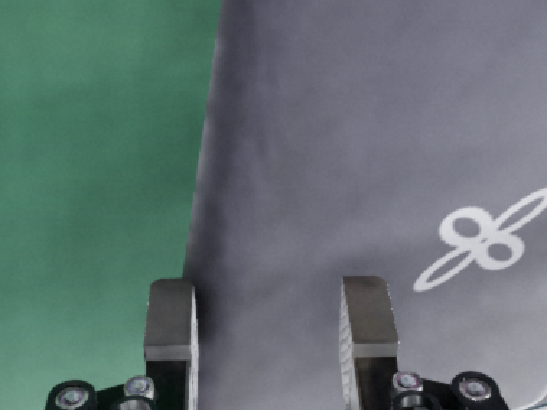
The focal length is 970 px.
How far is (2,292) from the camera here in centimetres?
24.0

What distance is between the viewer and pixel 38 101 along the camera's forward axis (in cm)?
19.8

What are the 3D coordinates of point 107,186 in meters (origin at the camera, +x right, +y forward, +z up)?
(-0.039, 0.226, 0.004)

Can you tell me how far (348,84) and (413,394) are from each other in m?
0.049

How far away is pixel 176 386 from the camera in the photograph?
0.510 ft

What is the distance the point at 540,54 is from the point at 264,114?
0.155 feet

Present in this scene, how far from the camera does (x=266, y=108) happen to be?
0.450 feet

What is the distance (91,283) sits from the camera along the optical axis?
9.93 inches

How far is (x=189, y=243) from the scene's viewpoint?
0.550 feet

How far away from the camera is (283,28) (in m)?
0.126

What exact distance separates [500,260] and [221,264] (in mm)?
69

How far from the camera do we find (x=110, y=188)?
8.93 inches

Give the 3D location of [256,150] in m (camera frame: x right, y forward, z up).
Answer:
(-0.003, 0.144, 0.008)

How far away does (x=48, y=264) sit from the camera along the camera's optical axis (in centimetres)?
23.9

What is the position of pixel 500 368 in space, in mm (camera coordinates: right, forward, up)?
(59, 254, -42)
